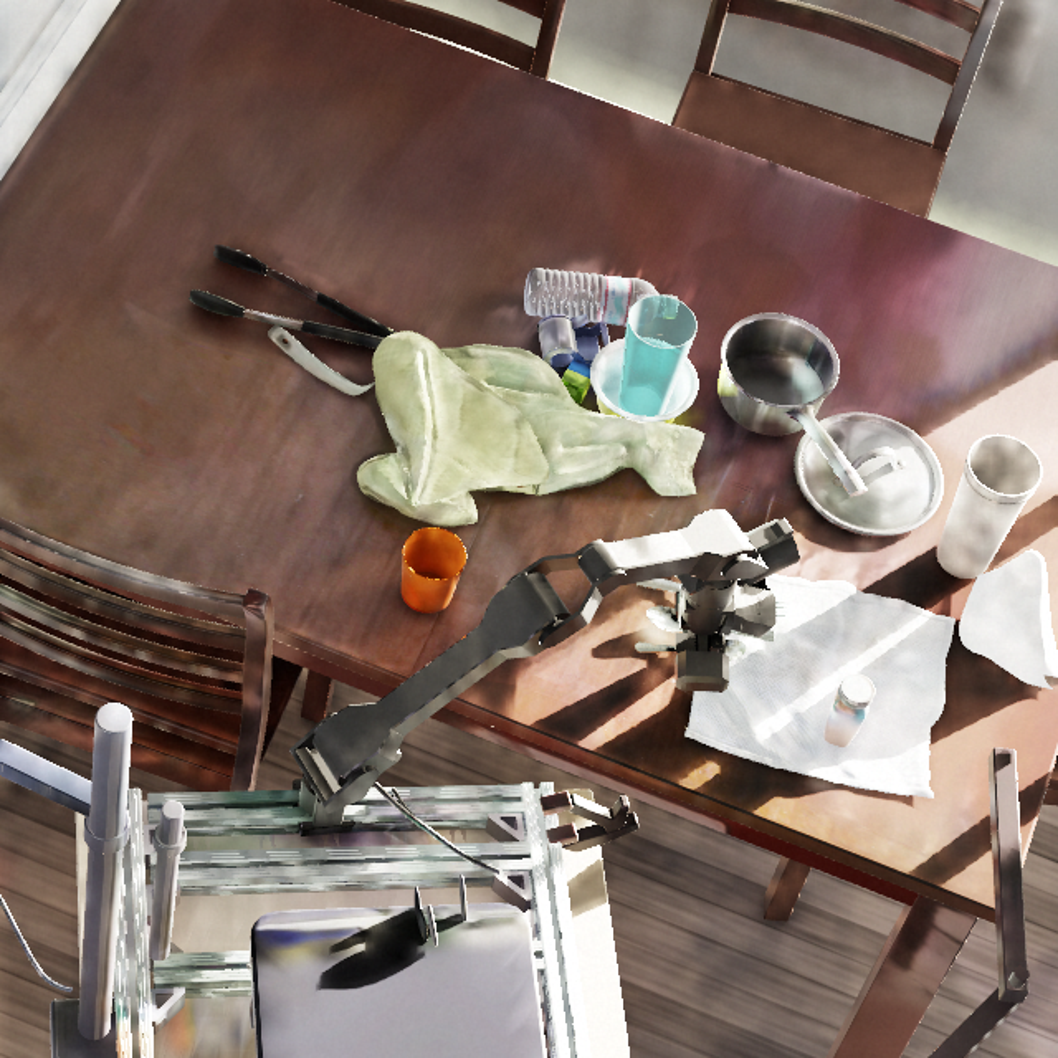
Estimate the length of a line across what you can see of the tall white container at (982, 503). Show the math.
True size ≈ 7.8 cm
Opposite edges: (955, 497), (1016, 517)
Apparent size = √((1016 − 955)² + (517 − 497)²) = 64 px
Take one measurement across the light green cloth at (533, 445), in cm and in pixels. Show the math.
True size ≈ 39.0 cm
Opposite edges: (387, 422), (692, 470)
Apparent size = √((692 − 387)² + (470 − 422)²) = 309 px
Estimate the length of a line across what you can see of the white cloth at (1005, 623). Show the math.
True size ≈ 11.1 cm
Opposite edges: (959, 630), (1049, 618)
Apparent size = √((1049 − 959)² + (630 − 618)²) = 91 px
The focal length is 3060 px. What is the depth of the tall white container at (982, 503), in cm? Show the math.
Distance from the camera = focal length × true size ÷ apparent size = 3060 × 7.8 ÷ 64 = 372.9 cm
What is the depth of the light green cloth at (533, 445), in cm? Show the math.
Distance from the camera = focal length × true size ÷ apparent size = 3060 × 39.0 ÷ 309 = 386.2 cm
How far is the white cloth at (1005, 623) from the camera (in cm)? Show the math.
Distance from the camera = focal length × true size ÷ apparent size = 3060 × 11.1 ÷ 91 = 373.3 cm
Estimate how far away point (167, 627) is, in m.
3.564
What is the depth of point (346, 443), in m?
3.808
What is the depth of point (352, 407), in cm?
384.2
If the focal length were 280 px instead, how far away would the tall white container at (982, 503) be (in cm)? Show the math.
Distance from the camera = focal length × true size ÷ apparent size = 280 × 7.8 ÷ 64 = 34.1 cm
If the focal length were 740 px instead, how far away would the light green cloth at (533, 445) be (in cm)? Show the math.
Distance from the camera = focal length × true size ÷ apparent size = 740 × 39.0 ÷ 309 = 93.4 cm
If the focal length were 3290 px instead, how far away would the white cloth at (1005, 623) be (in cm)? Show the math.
Distance from the camera = focal length × true size ÷ apparent size = 3290 × 11.1 ÷ 91 = 401.3 cm
